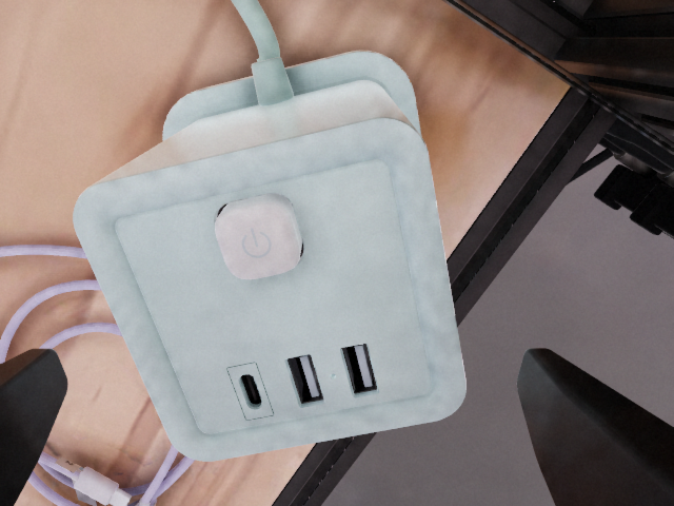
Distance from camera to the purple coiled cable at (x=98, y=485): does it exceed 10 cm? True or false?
True.

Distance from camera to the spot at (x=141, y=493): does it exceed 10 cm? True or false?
True.

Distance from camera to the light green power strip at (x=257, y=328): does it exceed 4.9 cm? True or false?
True.

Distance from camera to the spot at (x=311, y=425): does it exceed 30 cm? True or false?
False.

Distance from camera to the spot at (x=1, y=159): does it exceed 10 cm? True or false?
True.

